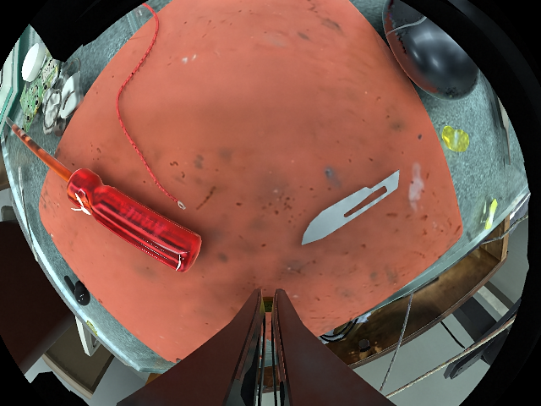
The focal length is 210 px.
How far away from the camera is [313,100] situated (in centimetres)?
8.0

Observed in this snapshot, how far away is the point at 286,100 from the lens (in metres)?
0.08

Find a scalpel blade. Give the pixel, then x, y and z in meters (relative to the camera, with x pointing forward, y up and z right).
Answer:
(329, 223), at (0.094, -0.010, 0.027)

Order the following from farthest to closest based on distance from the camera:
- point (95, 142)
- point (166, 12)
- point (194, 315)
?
1. point (194, 315)
2. point (95, 142)
3. point (166, 12)

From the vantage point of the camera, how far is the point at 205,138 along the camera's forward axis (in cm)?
8.5

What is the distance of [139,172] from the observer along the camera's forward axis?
0.295 ft

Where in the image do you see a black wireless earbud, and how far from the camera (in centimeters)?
(84, 297), 11.6 centimeters

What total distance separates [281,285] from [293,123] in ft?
0.27

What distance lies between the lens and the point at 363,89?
77mm

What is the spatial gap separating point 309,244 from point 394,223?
47 mm

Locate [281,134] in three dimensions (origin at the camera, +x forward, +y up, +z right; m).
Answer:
(0.085, 0.029, 0.004)

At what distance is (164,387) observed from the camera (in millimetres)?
27

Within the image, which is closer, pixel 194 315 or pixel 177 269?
pixel 177 269

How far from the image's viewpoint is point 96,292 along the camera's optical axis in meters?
0.12

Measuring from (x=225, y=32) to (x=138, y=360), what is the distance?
333 millimetres

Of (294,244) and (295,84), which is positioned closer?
(295,84)

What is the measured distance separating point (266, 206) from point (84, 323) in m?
0.33

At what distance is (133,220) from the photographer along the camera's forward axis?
3.09 inches

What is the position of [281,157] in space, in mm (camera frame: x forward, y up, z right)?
(88, 19, 5)

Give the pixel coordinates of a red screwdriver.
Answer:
[86, 189]
